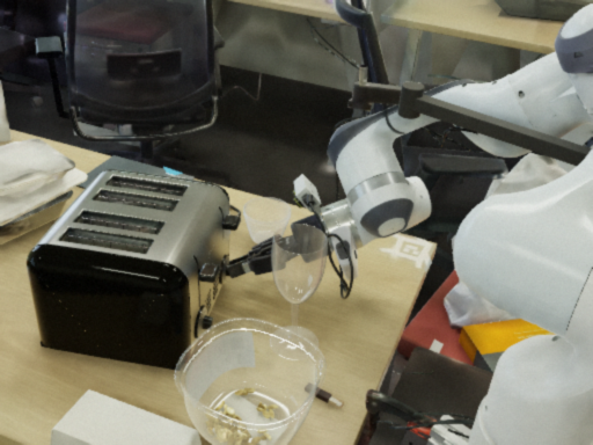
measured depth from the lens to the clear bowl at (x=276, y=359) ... 992 millimetres
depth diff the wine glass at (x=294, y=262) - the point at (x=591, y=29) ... 209 millimetres
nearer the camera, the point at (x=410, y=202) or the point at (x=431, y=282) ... the point at (x=410, y=202)
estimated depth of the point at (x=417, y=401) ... 1023 millimetres
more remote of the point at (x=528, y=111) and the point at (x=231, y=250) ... the point at (x=231, y=250)
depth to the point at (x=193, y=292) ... 995 millimetres
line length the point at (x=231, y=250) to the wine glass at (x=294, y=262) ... 362 millimetres
